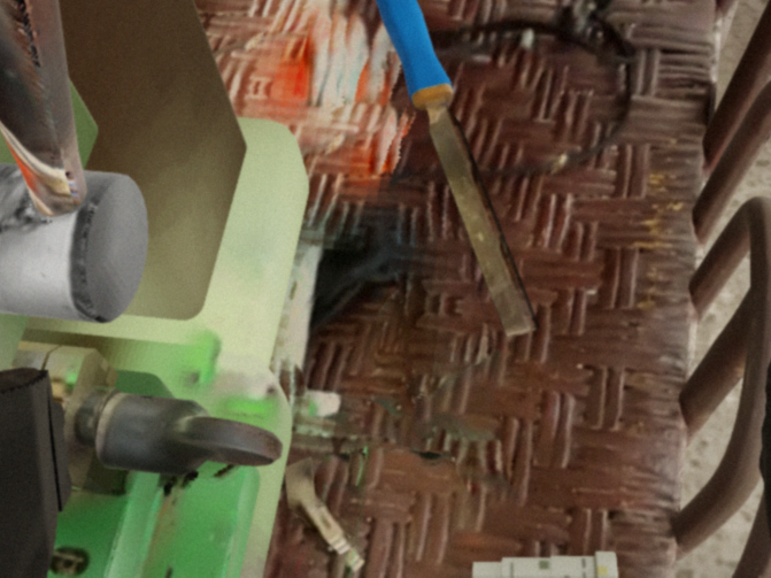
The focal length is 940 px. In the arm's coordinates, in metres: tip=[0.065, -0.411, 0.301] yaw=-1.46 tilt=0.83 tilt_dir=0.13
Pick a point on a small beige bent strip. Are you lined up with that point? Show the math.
Small beige bent strip: at (341, 541)
Going straight down, the gripper lands: below the image
Gap right in the image ≈ -0.049 m
Gap up in the image ≈ 0.055 m
Image right, in the arm's axes = (cos(yaw), sin(yaw)) = (cos(-1.46), sin(-1.46)) = (0.111, -0.994)
Image up, in the arm's axes = (-sin(yaw), cos(yaw)) = (0.994, 0.111)
Move = gap right * image right + gap up * image up = -0.049 * (0.111, -0.994) + 0.055 * (0.994, 0.111) = (0.049, 0.055) m
New position = tip + move = (0.065, -0.411) + (0.049, 0.055) = (0.114, -0.356) m
Length of the move = sqrt(0.049^2 + 0.055^2) = 0.074 m
Lined up (within 0.02 m)? 0.074 >= 0.02, so no
